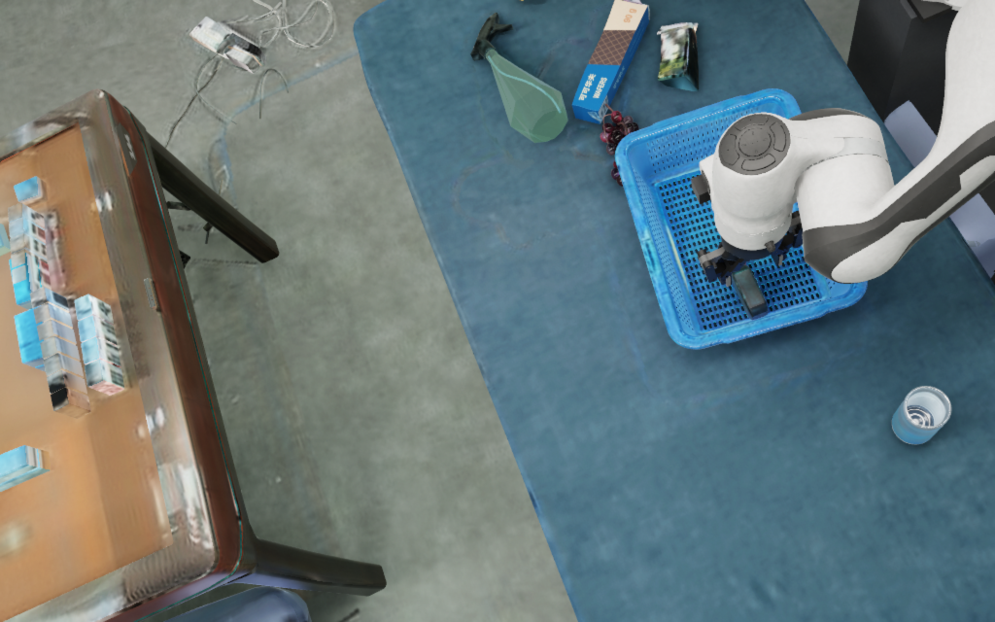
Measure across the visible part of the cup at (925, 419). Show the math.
Physical span: about 5.7 cm
Opposite edges: (904, 398), (937, 431)
Apparent span = sqrt((937 - 904)^2 + (431 - 398)^2) = 47 px
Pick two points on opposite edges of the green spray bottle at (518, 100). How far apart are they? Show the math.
Physical span: about 7.6 cm
Opposite edges: (508, 117), (533, 76)
Apparent span = sqrt((533 - 508)^2 + (117 - 76)^2) = 48 px
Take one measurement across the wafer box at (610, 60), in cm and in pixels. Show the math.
Physical span: about 6.4 cm
Opposite edges: (592, 52), (627, 67)
Apparent span = sqrt((627 - 592)^2 + (67 - 52)^2) = 38 px
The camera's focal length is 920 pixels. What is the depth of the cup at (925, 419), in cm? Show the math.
Depth = focal length * physical span / apparent span = 920 * 5.7 / 47 = 111.6 cm
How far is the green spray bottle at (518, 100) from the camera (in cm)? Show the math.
Depth = focal length * physical span / apparent span = 920 * 7.6 / 48 = 145.7 cm
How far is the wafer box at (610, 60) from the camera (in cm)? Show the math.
Depth = focal length * physical span / apparent span = 920 * 6.4 / 38 = 154.9 cm
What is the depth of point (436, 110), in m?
1.58
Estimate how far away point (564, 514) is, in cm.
130.6
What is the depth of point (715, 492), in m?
1.27
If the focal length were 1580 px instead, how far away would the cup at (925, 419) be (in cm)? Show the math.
Depth = focal length * physical span / apparent span = 1580 * 5.7 / 47 = 191.6 cm
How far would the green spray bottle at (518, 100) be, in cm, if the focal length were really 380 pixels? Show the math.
Depth = focal length * physical span / apparent span = 380 * 7.6 / 48 = 60.2 cm
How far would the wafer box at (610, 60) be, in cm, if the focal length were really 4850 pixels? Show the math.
Depth = focal length * physical span / apparent span = 4850 * 6.4 / 38 = 816.8 cm
